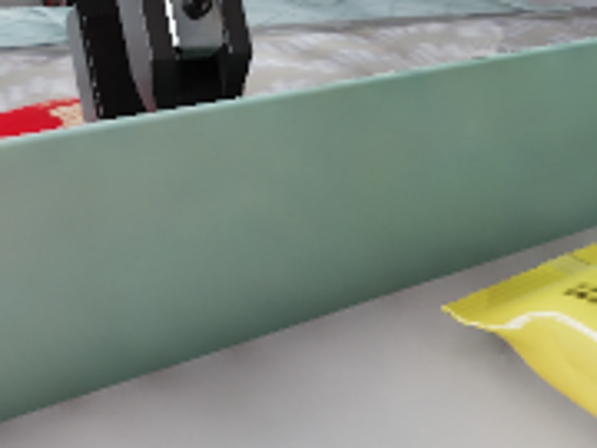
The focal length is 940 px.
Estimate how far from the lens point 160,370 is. 17.5cm
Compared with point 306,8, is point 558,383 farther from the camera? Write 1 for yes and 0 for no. 0
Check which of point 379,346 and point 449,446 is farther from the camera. point 379,346
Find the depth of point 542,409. 17.0cm
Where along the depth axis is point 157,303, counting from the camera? 16.8cm
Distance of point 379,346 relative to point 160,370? 4.2cm
